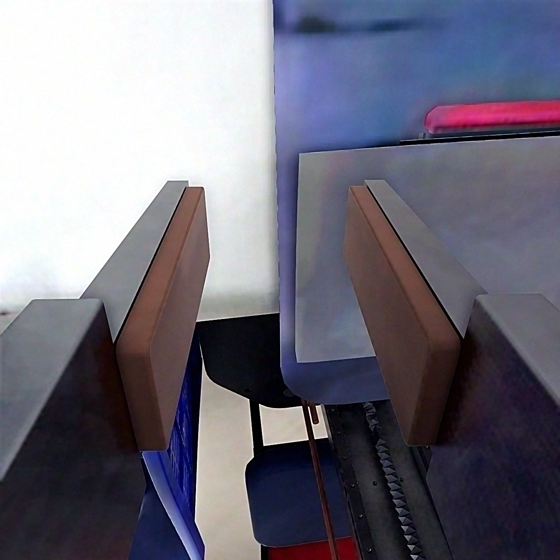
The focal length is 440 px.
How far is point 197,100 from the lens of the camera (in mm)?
106

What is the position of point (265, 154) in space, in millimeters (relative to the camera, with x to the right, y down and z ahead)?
(-4, -33, 116)

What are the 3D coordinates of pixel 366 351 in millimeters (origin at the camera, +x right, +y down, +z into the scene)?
(32, 26, 163)

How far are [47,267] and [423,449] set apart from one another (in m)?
0.627

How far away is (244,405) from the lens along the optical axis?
1.381m

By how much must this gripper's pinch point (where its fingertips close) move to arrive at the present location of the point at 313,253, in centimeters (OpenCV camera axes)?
(1.0, 0.3, 4.7)

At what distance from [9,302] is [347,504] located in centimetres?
57.4

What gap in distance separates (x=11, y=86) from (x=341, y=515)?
100.3 centimetres

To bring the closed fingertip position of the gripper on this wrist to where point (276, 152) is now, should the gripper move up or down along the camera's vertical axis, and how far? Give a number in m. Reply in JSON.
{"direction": "up", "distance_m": 0.022}

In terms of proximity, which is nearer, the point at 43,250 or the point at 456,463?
the point at 456,463

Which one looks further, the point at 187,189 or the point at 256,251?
the point at 256,251

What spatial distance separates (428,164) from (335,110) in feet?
0.097

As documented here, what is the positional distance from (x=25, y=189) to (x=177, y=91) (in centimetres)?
4.7

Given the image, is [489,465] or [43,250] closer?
[489,465]

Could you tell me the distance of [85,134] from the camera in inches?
4.21

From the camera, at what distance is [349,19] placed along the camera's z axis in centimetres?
9.6

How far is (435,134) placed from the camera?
0.379 ft

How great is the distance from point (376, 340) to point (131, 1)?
8.5cm

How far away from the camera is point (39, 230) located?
12.1 cm

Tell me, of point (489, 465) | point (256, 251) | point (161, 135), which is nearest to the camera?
point (489, 465)

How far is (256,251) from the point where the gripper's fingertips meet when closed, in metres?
0.051

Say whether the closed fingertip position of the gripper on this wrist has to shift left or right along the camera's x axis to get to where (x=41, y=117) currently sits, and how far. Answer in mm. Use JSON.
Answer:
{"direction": "left", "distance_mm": 55}

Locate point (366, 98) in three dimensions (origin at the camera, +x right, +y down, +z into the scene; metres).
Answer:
(0.021, -0.044, 0.107)

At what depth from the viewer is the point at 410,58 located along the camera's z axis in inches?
4.06

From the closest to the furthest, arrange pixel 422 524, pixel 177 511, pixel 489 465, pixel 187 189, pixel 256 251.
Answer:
pixel 489 465
pixel 187 189
pixel 256 251
pixel 177 511
pixel 422 524

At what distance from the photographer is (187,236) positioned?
62 mm

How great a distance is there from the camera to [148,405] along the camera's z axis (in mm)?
45
